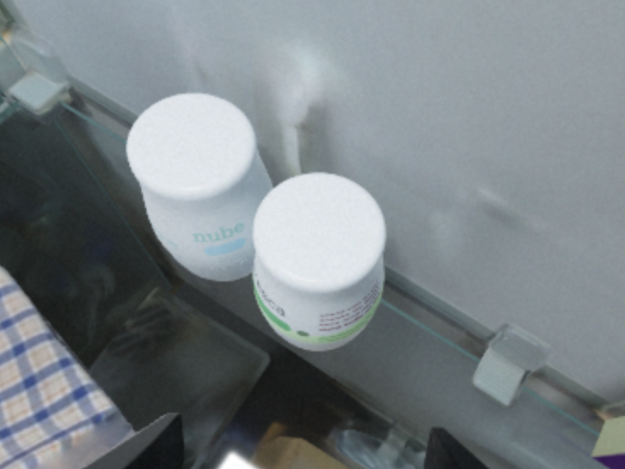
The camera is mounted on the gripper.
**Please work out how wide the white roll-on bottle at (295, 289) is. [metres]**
0.043 m

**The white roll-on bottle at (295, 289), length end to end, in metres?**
0.067 m

